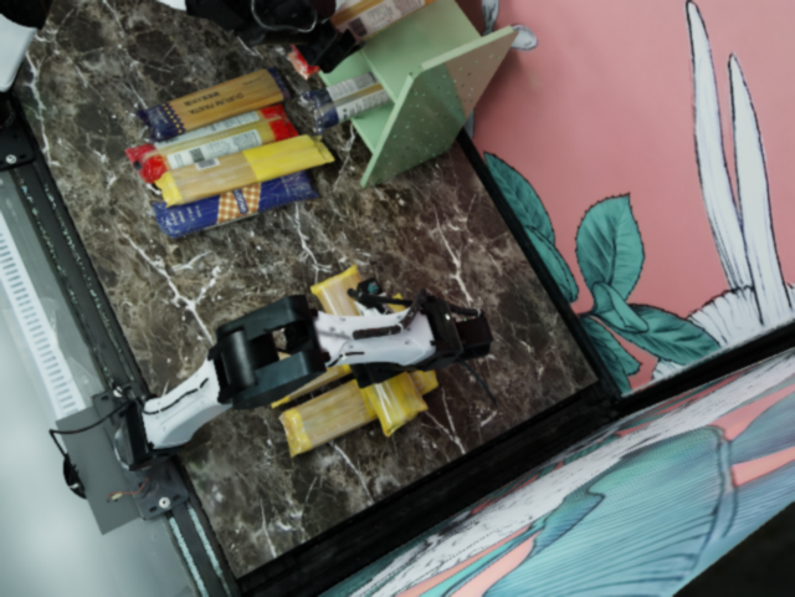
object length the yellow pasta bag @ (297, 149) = 29 cm
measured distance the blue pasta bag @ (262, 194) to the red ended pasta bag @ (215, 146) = 12 cm
